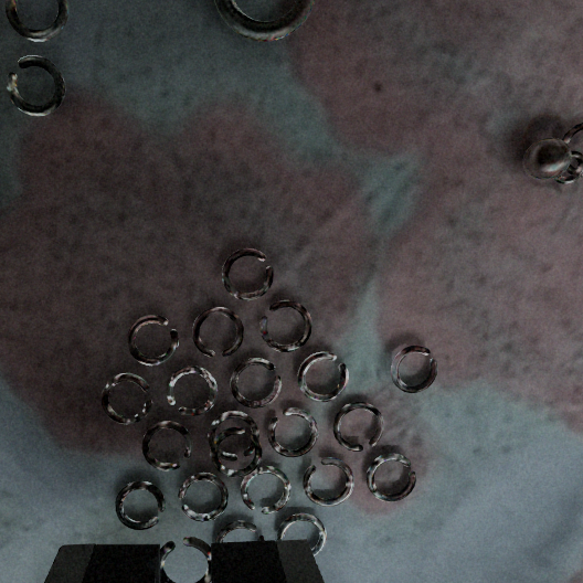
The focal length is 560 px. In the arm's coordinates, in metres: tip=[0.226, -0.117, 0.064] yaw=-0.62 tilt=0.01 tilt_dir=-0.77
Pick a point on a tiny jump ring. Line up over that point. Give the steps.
Tiny jump ring: at (187, 435)
Where the gripper would land: (186, 534)
Offset right in the picture ≈ 0.000 m
Offset up in the picture ≈ 0.019 m
Picture right, in the arm's axes = (cos(yaw), sin(yaw)) = (cos(-0.62), sin(-0.62)) = (0.814, -0.581)
Picture up, in the arm's axes = (-sin(yaw), cos(yaw)) = (0.581, 0.814)
Move = offset right × picture right + offset up × picture up = 0.000 × (0.814, -0.581) + 0.019 × (0.581, 0.814) = (0.011, 0.015) m
Goal = tip + move = (0.226, -0.117) + (0.011, 0.015) = (0.237, -0.102) m
Distance to move = √(0.011² + 0.015²) = 0.019 m
Lined up already (within 0.02 m)? 0.019 < 0.02, so yes
